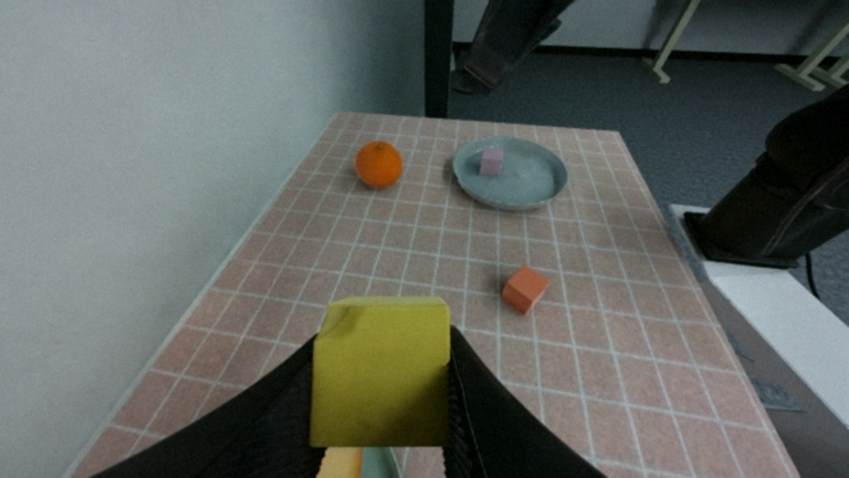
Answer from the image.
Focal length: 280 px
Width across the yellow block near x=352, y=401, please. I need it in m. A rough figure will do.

0.03

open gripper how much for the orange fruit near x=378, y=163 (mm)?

72

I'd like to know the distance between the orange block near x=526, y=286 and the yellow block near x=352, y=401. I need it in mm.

263

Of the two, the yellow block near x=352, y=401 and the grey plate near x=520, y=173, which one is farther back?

grey plate

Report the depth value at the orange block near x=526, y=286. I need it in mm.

298

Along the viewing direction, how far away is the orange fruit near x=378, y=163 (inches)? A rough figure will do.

16

